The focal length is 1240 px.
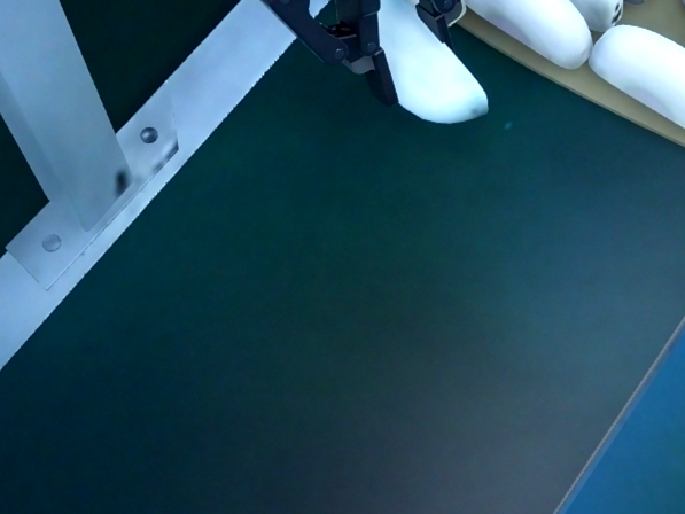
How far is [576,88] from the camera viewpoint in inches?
29.17

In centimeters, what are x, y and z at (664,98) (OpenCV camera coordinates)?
(18.6, -9.2, 71.2)

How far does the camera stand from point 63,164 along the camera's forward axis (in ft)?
2.180

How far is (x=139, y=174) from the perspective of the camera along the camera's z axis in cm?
73.8

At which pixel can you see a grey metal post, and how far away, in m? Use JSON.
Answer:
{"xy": [106, 173], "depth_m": 0.706}

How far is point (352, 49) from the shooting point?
650 millimetres

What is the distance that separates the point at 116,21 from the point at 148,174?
13.9cm

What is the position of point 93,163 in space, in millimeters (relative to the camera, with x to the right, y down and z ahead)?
(-138, -52, 689)

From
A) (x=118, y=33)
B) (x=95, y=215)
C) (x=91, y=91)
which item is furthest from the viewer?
(x=118, y=33)

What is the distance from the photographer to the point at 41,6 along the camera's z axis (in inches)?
22.87

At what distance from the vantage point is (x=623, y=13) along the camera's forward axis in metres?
0.764

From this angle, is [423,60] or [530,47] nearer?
[423,60]

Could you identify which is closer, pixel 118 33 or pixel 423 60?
pixel 423 60

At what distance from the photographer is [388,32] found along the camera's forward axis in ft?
2.243

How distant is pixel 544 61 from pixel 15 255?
13.22 inches

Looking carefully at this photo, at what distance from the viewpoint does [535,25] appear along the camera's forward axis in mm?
736

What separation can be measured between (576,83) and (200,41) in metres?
0.245

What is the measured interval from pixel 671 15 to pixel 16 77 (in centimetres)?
40.1
